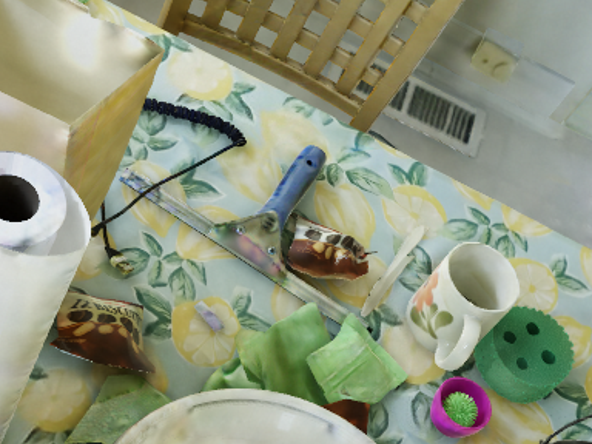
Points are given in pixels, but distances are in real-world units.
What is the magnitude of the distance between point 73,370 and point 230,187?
0.288 metres

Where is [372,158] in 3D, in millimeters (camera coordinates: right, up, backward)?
(86, 72, -1537)

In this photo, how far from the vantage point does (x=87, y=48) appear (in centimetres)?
113.1

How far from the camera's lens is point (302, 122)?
5.013 feet

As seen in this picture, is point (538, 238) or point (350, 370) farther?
point (538, 238)

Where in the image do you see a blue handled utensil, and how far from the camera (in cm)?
(261, 247), 138.7 cm

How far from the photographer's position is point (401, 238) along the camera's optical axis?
4.881ft

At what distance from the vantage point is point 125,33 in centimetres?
110.9

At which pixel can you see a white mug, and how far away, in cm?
(489, 290), 142.3 cm

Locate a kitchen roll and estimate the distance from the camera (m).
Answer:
[2, 318], 1.025 m

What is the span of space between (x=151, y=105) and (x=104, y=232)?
0.175 metres

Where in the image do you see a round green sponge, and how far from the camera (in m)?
(543, 359), 1.438 m

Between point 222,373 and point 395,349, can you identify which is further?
point 395,349

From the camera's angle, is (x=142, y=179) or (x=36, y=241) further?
(x=142, y=179)

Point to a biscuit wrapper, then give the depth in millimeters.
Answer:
(91, 332), 1241 millimeters

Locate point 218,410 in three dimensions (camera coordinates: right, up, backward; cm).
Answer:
(-6.9, -16.7, -121.5)

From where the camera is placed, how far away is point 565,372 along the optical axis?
141.7 cm

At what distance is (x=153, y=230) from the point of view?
1.371 m

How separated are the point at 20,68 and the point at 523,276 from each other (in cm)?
63.2

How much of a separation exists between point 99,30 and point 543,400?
2.072ft

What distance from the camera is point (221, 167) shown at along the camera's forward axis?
1.449 metres

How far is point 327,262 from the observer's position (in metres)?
1.390
